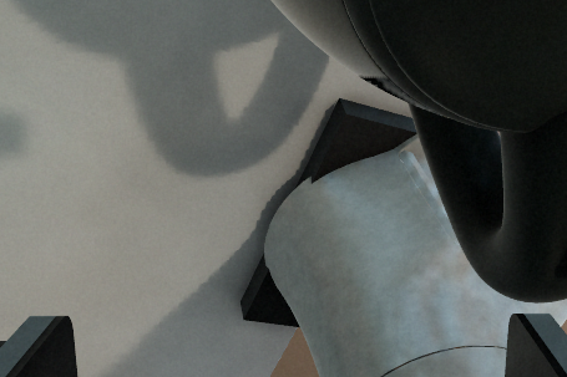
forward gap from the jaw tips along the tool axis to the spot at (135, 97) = 26.5 cm.
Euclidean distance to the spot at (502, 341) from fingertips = 23.3 cm.
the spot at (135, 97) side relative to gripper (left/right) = Left.
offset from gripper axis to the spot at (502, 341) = 9.7 cm to the right; 8.8 cm down.
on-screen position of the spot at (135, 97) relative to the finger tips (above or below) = Above.
